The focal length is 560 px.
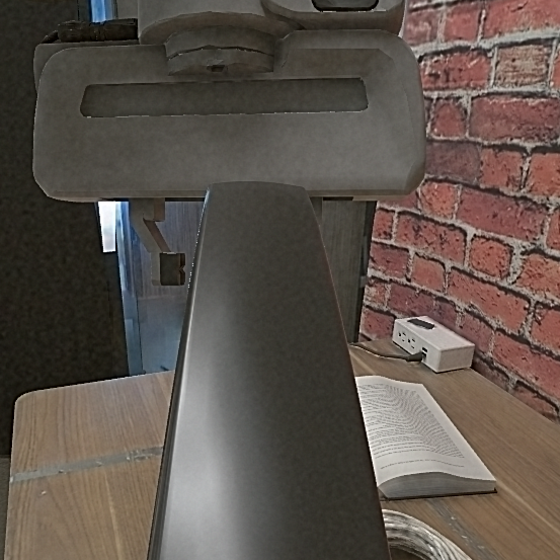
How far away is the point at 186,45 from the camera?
0.27 meters

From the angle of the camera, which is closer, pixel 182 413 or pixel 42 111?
pixel 182 413

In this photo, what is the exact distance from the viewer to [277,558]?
0.198 ft

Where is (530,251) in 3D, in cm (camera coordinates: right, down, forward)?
(36.8, -3.9, 84.1)

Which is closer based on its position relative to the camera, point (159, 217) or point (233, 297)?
point (233, 297)

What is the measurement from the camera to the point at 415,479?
0.63 m

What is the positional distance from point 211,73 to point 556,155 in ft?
2.14

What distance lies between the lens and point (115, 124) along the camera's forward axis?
28.6 centimetres

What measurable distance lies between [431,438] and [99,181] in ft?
1.87

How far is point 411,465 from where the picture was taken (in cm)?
64.3

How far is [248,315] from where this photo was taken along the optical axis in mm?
97

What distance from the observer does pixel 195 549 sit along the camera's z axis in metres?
0.06

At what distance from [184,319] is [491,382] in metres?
0.91

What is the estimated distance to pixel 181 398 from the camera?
0.08 m

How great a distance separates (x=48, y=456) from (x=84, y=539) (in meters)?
0.17

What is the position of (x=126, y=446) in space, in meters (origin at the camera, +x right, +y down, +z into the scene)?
(-0.206, 0.222, 0.718)

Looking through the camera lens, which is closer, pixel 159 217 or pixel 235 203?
pixel 235 203

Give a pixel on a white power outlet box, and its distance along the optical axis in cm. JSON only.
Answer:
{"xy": [448, 345], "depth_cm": 93.8}
